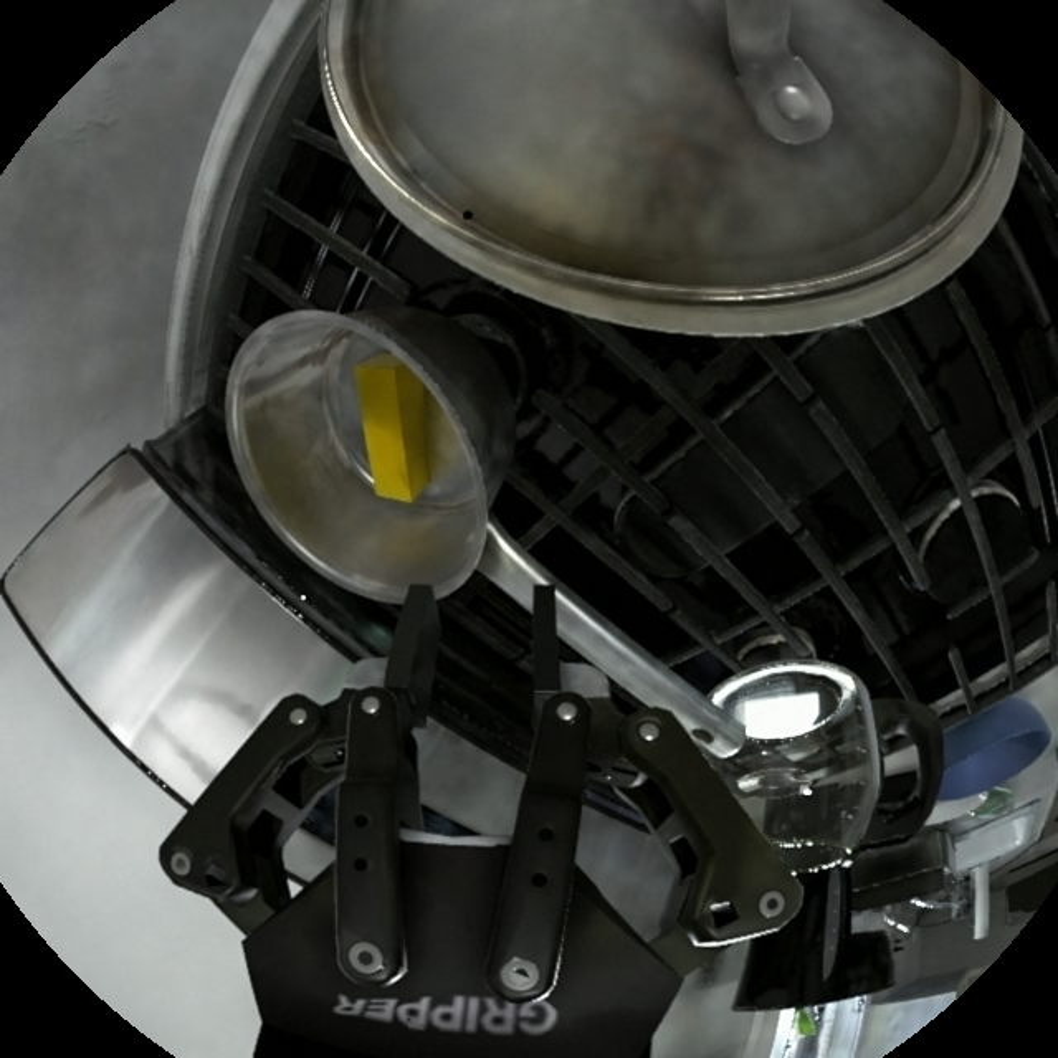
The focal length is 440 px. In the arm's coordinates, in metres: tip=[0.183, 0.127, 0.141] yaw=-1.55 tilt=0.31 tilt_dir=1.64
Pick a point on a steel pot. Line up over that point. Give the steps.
Steel pot: at (700, 293)
Going straight down, the gripper lands at: (575, 437)
Offset right in the image ≈ 0.048 m
Offset up in the image ≈ 0.094 m
Image right, in the arm's axes = (cos(yaw), sin(yaw)) = (cos(-1.55), sin(-1.55)) = (0.021, -1.000)
Image up, in the arm's axes = (-sin(yaw), cos(yaw)) = (1.000, 0.021)
Move = offset right × image right + offset up × image up = 0.048 × (0.021, -1.000) + 0.094 × (1.000, 0.021) = (0.095, -0.046) m
New position = tip + move = (0.183, 0.127) + (0.095, -0.046) = (0.278, 0.081) m
Distance to move = √(0.095² + (-0.046)²) = 0.106 m
Already lined up (within 0.02 m)? 0.106 ≥ 0.02, so no
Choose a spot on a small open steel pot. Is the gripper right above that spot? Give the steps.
Small open steel pot: at (443, 536)
Going straight down, the gripper lands at: (575, 437)
Offset right in the image ≈ -0.066 m
Offset up in the image ≈ -0.055 m
Image right, in the arm's axes = (cos(yaw), sin(yaw)) = (cos(-1.55), sin(-1.55)) = (0.021, -1.000)
Image up, in the arm's axes = (-sin(yaw), cos(yaw)) = (1.000, 0.021)
Move = offset right × image right + offset up × image up = -0.066 × (0.021, -1.000) + (-0.055) × (1.000, 0.021) = (-0.056, 0.065) m
New position = tip + move = (0.183, 0.127) + (-0.056, 0.065) = (0.127, 0.192) m
Distance to move = √((-0.056)² + 0.065²) = 0.086 m
Lined up (within 0.02 m)? 0.086 ≥ 0.02, so no
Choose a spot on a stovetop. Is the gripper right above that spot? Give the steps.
Stovetop: at (994, 457)
Going straight down, the gripper lands at: (575, 437)
Offset right in the image ≈ 0.248 m
Offset up in the image ≈ 0.049 m, ignoring height (the point only appears below the landing spot because of the viewpoint)
Image right, in the arm's axes = (cos(yaw), sin(yaw)) = (cos(-1.55), sin(-1.55)) = (0.021, -1.000)
Image up, in the arm's axes = (-sin(yaw), cos(yaw)) = (1.000, 0.021)
Move = offset right × image right + offset up × image up = 0.248 × (0.021, -1.000) + 0.049 × (1.000, 0.021) = (0.054, -0.247) m
New position = tip + move = (0.183, 0.127) + (0.054, -0.247) = (0.237, -0.120) m
Distance to move = √(0.054² + (-0.247)²) = 0.253 m
Lined up (within 0.02 m)? 0.253 ≥ 0.02, so no
